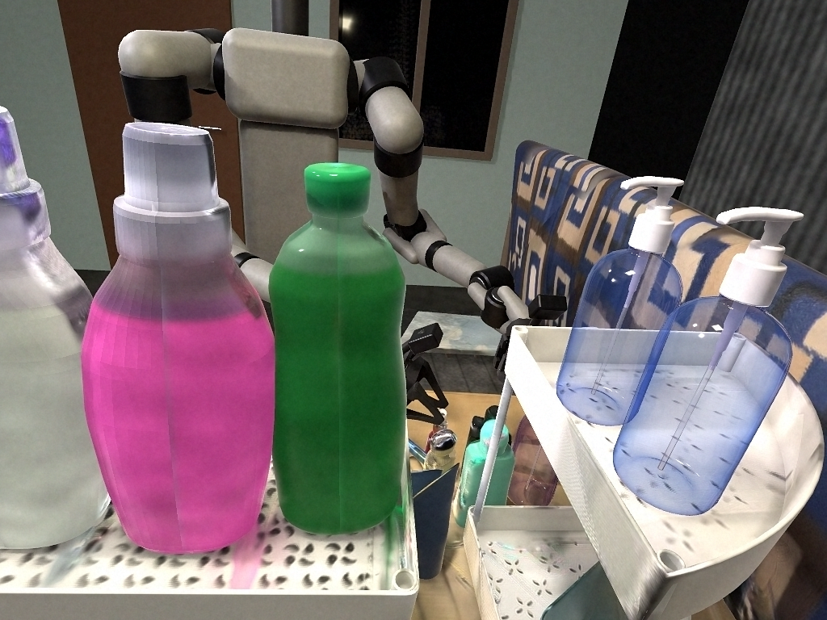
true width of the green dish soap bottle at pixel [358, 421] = 0.072 m
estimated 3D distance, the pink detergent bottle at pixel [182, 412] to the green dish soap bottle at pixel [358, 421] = 0.092 m
